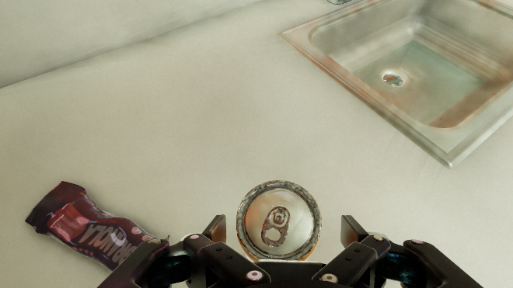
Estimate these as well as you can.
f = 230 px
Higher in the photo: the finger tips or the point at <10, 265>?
The finger tips
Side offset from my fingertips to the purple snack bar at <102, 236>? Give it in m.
Left by 0.173 m
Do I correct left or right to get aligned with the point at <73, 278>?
Left
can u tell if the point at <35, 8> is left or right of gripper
Left
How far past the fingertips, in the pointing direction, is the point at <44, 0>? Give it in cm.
16.1 cm
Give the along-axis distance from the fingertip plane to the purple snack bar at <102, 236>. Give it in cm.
3.4 cm
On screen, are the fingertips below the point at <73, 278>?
No
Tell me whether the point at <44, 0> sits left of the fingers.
Yes
